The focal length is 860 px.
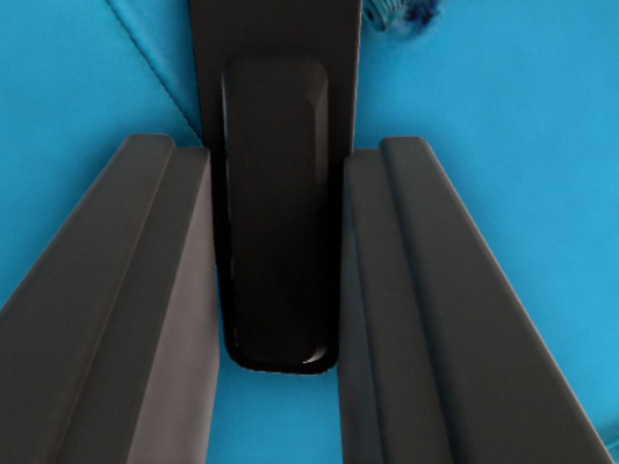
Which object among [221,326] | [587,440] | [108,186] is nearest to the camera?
[587,440]

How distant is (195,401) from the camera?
63 millimetres

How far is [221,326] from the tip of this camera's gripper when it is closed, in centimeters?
1.4

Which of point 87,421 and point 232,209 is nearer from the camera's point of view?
point 87,421

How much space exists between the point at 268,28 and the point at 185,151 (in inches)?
0.48

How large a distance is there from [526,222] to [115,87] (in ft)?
0.14

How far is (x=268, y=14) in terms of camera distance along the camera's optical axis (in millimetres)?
67

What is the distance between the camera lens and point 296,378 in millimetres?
91

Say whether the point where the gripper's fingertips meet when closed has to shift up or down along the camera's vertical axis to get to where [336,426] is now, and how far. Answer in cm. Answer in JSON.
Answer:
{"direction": "down", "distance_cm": 1.9}

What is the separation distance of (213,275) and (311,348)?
1.1cm

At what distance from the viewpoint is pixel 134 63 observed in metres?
0.08

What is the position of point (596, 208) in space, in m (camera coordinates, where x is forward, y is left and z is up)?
(0.084, -0.028, 0.002)

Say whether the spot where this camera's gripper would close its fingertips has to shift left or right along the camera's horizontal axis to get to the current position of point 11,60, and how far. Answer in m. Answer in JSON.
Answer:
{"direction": "left", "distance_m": 0.023}

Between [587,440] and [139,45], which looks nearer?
[587,440]

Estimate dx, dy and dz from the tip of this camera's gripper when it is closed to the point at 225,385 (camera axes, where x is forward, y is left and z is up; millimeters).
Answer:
(13, 6, -14)

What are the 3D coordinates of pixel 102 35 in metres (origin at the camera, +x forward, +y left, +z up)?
(0.075, 0.018, 0.017)

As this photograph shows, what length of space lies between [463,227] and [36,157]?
42mm

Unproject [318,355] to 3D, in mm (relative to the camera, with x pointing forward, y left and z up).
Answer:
(76, -1, -11)

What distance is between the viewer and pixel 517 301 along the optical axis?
0.158 ft

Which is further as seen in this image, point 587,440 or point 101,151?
point 101,151

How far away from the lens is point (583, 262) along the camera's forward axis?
0.09 m

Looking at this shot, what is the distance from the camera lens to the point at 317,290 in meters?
0.07

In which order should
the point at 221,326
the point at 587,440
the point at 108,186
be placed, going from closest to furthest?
the point at 587,440 → the point at 108,186 → the point at 221,326

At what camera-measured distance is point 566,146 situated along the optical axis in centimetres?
8.1

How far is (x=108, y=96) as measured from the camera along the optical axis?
77mm
